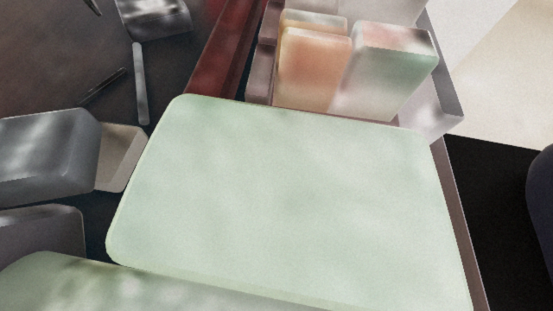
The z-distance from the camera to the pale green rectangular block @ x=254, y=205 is 94 mm.
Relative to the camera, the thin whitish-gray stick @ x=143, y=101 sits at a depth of 160 mm.
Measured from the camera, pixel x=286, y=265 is 84 mm away.
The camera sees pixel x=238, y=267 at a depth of 83 mm.
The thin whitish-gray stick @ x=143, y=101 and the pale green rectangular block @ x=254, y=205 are 123 mm apart.
